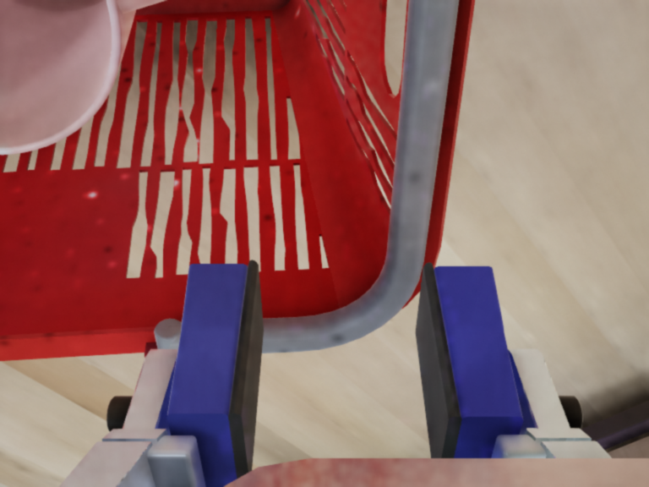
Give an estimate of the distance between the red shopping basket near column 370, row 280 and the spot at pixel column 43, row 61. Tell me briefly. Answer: Somewhere around 0.132 m.
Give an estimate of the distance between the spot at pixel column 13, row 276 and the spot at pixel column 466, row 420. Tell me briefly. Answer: Somewhere around 0.149 m.
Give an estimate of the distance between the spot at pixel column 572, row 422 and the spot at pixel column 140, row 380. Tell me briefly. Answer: Somewhere around 0.066 m.
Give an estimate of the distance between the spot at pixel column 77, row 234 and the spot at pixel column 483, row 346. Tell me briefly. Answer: Somewhere around 0.142 m.
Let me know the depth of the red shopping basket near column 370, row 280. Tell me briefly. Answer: It's about 0.198 m away.
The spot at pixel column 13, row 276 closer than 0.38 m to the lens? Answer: Yes
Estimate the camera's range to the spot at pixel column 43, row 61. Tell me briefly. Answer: The camera is 0.235 m from the spot at pixel column 43, row 61.
